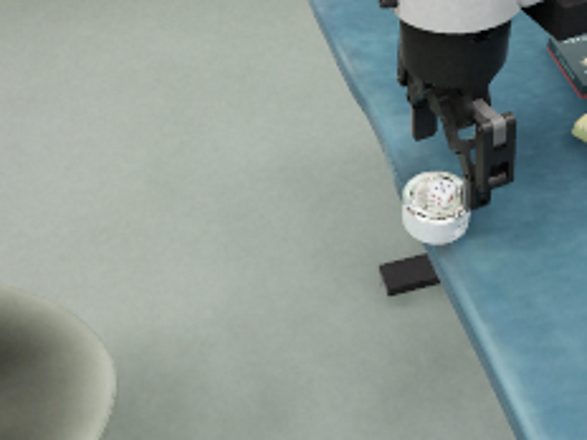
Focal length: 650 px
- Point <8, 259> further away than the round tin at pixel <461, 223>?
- yes
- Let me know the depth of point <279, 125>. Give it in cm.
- approx. 180.4 centimeters
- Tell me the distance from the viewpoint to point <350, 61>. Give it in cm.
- approx. 75.7 centimeters
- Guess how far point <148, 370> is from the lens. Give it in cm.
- approx. 134.6 centimeters
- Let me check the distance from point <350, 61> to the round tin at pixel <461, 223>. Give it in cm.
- approx. 29.1 centimeters
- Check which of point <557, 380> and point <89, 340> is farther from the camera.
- point <89, 340>
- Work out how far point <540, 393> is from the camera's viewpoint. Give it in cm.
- approx. 46.8 centimeters
